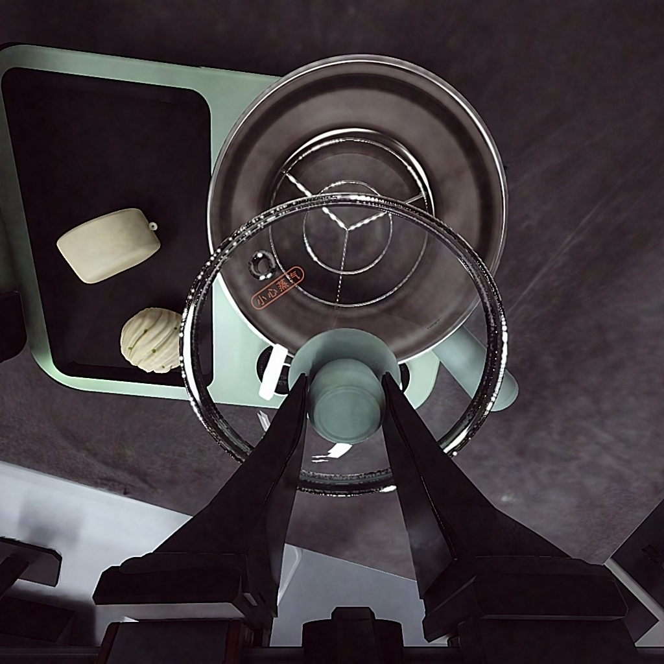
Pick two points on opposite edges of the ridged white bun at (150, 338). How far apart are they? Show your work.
Physical size ≈ 5.3 cm
Endpoints: (149, 372), (152, 307)
Size in pixels = sqrt((152 - 149)^2 + (372 - 307)^2) = 65 px
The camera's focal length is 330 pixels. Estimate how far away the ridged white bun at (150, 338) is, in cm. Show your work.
Distance from the camera = focal length * physical size / size in pixels = 330 * 5.3 / 65 = 26.9 cm
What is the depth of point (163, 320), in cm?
26.3
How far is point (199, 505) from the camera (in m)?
0.423
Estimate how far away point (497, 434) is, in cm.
38.6
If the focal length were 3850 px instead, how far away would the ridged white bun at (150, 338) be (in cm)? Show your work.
Distance from the camera = focal length * physical size / size in pixels = 3850 * 5.3 / 65 = 313.9 cm
